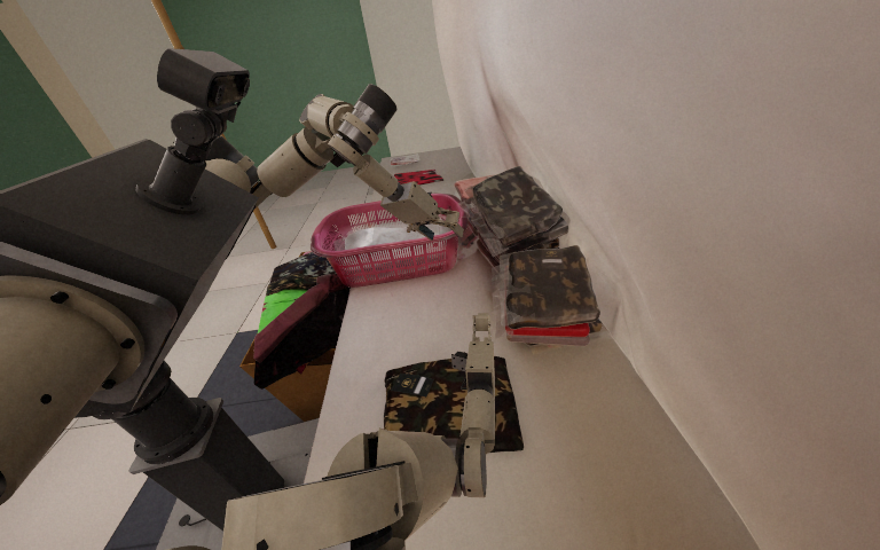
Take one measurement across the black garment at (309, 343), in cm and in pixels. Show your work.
Physical size: about 11.9 cm
Endpoints: (293, 326), (320, 355)
Apparent size = sqrt((320 - 293)^2 + (355 - 326)^2) = 40 px
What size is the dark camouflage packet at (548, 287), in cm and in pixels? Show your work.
Physical size: about 21.9 cm
Endpoints: (499, 292), (592, 283)
Apparent size = sqrt((592 - 499)^2 + (292 - 283)^2) = 93 px
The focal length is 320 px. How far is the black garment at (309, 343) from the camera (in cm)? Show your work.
Depth = focal length * physical size / apparent size = 320 * 11.9 / 40 = 95.2 cm
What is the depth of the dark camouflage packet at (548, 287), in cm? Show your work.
Depth = focal length * physical size / apparent size = 320 * 21.9 / 93 = 75.4 cm
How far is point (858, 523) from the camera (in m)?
0.236
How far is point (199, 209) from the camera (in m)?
0.470
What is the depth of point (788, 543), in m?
0.350
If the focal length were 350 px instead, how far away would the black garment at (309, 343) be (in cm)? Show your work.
Depth = focal length * physical size / apparent size = 350 * 11.9 / 40 = 104.1 cm
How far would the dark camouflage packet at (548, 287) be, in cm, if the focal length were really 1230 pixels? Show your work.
Depth = focal length * physical size / apparent size = 1230 * 21.9 / 93 = 289.6 cm
